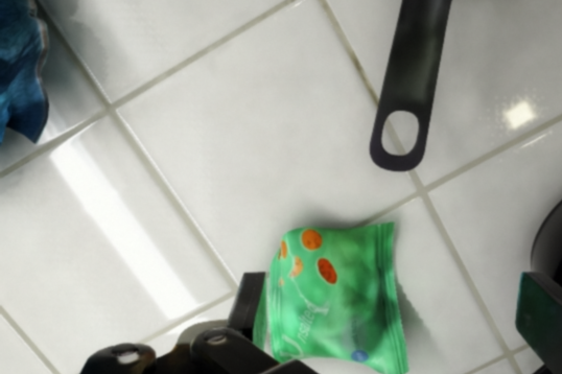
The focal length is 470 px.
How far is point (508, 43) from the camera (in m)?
0.222
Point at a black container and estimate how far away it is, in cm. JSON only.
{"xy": [420, 22], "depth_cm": 17.5}
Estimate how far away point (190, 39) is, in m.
0.216
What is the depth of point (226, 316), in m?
0.255
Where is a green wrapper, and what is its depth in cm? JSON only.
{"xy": [353, 274], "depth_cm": 23.5}
